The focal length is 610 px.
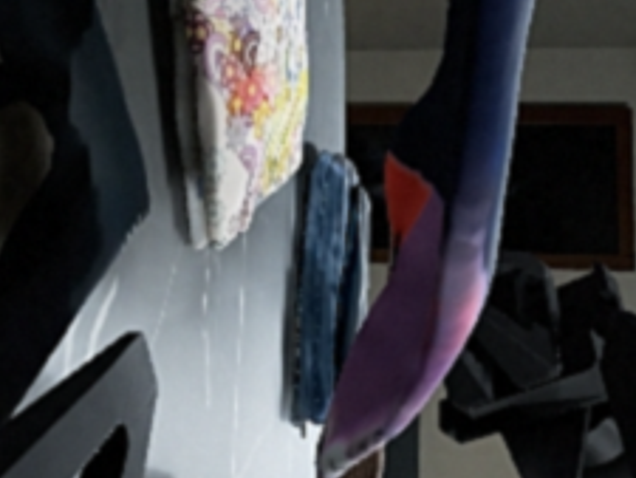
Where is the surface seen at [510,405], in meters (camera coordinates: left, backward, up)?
(-0.094, -0.305, -0.080)

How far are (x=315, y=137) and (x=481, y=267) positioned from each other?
74.8cm

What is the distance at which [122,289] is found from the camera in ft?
1.099

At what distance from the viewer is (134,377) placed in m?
0.105

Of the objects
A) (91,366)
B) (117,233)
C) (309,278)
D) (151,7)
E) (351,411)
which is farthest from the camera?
(309,278)

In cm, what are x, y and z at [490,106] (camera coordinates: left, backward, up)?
(-3.0, -10.4, 2.3)

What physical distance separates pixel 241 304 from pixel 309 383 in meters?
0.223

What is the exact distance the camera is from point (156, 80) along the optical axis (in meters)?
0.359

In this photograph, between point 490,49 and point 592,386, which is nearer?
point 490,49

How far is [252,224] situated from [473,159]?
1.542 feet

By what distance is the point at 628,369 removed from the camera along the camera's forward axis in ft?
0.325

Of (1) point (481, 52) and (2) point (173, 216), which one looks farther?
(2) point (173, 216)

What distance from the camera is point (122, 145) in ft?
0.866

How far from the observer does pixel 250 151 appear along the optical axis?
16.64 inches

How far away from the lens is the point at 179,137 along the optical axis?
0.388m

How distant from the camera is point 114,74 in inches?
10.03

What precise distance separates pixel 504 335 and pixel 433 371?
12.5 cm
